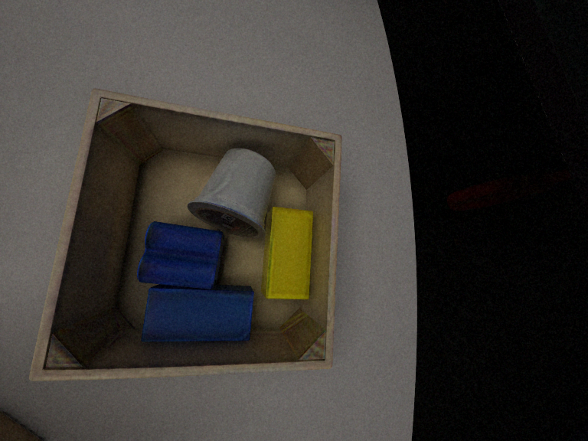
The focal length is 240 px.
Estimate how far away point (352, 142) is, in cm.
21.8
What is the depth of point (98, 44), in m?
0.178
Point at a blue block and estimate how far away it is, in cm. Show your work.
Position in the image: (162, 313)
Edge pixels: (145, 312), (251, 313)
Size in pixels = √((251 - 145)² + (313 - 312)²) = 106 px
Real size ≈ 5.8 cm
Depth = focal length × real size / size in pixels = 240 × 5.8 / 106 = 13.1 cm
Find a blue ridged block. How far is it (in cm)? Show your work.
Position in the image: (181, 246)
Edge pixels: (176, 285), (185, 225)
Size in pixels = √((185 - 176)² + (285 - 225)²) = 61 px
Real size ≈ 3.4 cm
Depth = focal length × real size / size in pixels = 240 × 3.4 / 61 = 13.4 cm
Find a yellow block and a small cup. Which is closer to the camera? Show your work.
Yellow block: pixel (294, 232), depth ≈ 16.1 cm
Small cup: pixel (239, 197), depth ≈ 13.8 cm
Comparison: 13.8 < 16.1
Answer: small cup
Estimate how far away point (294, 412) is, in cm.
17.5
